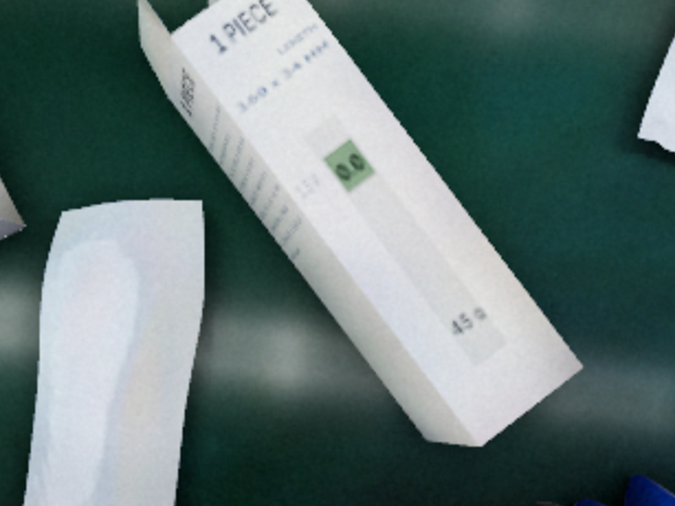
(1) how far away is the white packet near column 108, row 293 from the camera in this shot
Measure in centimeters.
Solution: 20.6 centimeters
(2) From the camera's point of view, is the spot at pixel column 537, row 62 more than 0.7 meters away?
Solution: no
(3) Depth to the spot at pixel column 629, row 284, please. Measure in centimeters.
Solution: 26.1 centimeters
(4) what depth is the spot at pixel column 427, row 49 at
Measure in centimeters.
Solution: 26.3 centimeters
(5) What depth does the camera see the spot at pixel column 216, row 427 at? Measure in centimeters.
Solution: 22.9 centimeters
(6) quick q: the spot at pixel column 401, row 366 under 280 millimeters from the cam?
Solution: yes
